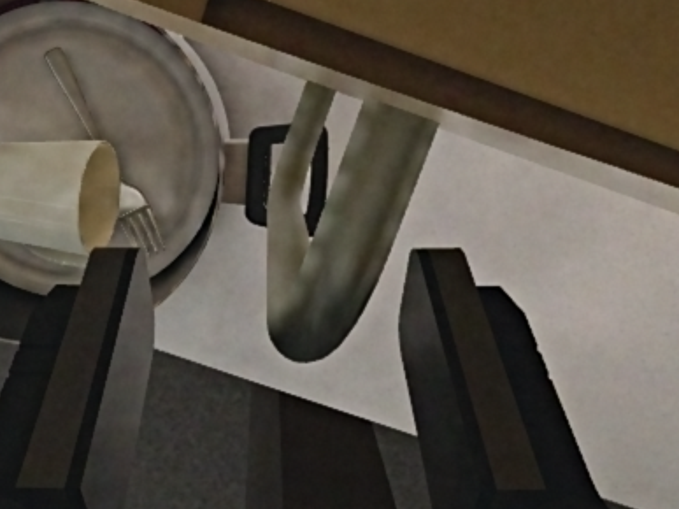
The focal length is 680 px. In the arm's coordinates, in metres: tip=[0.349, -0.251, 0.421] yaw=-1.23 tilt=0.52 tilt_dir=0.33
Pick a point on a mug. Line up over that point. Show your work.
Mug: pixel (58, 195)
Spot straight below the gripper: (269, 113)
Gap right in the image: about -0.134 m
Gap up in the image: about -0.044 m
Image right, in the arm's axes = (cos(yaw), sin(yaw)) = (cos(-1.23), sin(-1.23)) = (0.334, -0.942)
Image up, in the arm's axes = (-sin(yaw), cos(yaw)) = (0.942, 0.334)
Move = gap right * image right + gap up * image up = -0.134 * (0.334, -0.942) + (-0.044) * (0.942, 0.334) = (-0.086, 0.112) m
New position = tip + move = (0.349, -0.251) + (-0.086, 0.112) = (0.263, -0.139) m
Length of the move = sqrt((-0.086)^2 + 0.112^2) = 0.141 m
Already lined up (within 0.02 m)? 0.141 >= 0.02, so no
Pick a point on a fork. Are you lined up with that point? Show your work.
Fork: pixel (57, 57)
Spot straight below the gripper: (269, 113)
Gap right in the image: about -0.155 m
Gap up in the image: about 0.044 m
Image right, in the arm's axes = (cos(yaw), sin(yaw)) = (cos(-1.23), sin(-1.23)) = (0.334, -0.942)
Image up, in the arm's axes = (-sin(yaw), cos(yaw)) = (0.942, 0.334)
Move = gap right * image right + gap up * image up = -0.155 * (0.334, -0.942) + 0.044 * (0.942, 0.334) = (-0.010, 0.161) m
New position = tip + move = (0.349, -0.251) + (-0.010, 0.161) = (0.339, -0.090) m
Length of the move = sqrt((-0.010)^2 + 0.161^2) = 0.161 m
Lined up (within 0.02 m)? 0.161 >= 0.02, so no
